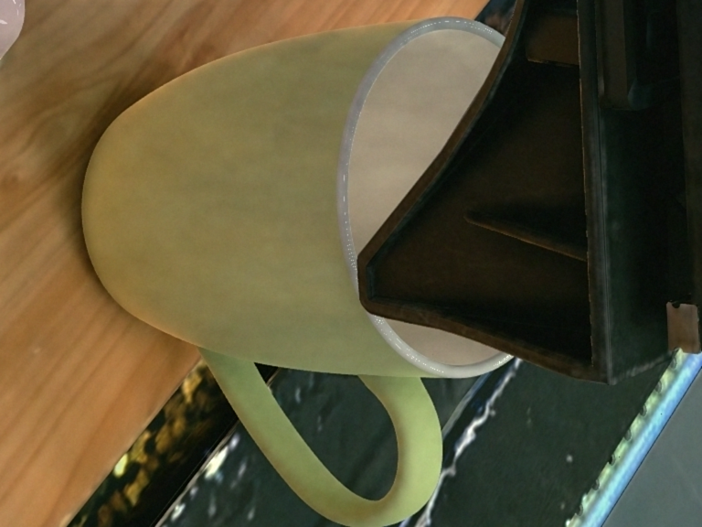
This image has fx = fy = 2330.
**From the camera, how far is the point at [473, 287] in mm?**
About 464 mm.

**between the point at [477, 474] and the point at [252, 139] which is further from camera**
The point at [477, 474].

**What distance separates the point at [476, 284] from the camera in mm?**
About 463 mm.

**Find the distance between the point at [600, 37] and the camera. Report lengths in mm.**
About 405 mm.

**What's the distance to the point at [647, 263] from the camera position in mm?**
About 425 mm.

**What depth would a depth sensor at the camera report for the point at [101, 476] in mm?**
About 585 mm.

